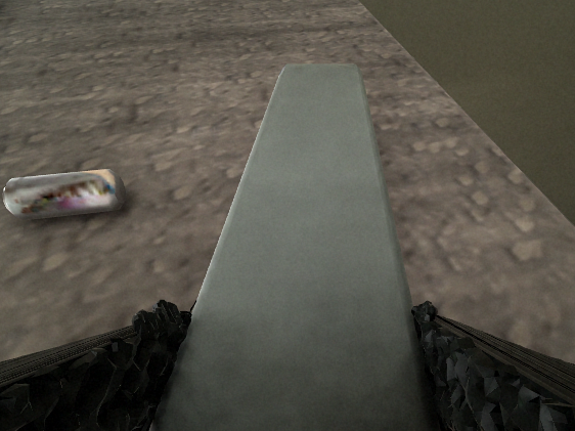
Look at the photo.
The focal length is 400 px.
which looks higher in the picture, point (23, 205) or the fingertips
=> Point (23, 205).
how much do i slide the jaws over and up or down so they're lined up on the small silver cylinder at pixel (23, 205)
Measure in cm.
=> Left by 10.4 centimetres, then up by 0.8 centimetres.
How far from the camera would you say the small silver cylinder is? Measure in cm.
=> 14.2 centimetres.
